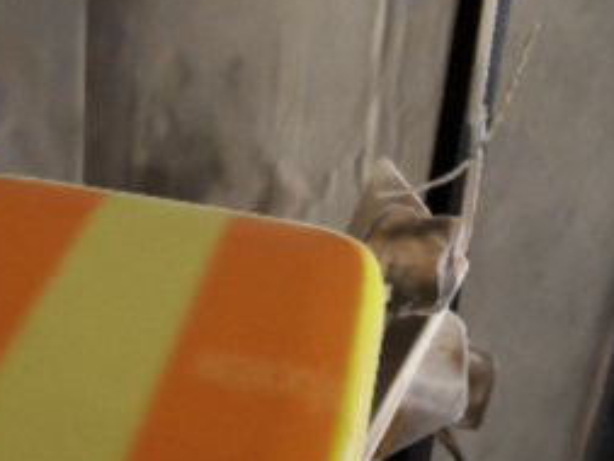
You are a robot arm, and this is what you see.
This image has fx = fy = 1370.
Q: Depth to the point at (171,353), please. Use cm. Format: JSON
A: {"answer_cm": 19.5}
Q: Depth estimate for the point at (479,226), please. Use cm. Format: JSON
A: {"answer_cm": 80.5}
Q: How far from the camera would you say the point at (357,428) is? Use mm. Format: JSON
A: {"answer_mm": 190}
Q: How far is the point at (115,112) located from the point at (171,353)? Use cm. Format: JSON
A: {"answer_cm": 34.9}
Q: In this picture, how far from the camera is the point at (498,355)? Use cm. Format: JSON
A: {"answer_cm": 89.8}
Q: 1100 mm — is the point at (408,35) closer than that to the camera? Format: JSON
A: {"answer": true}
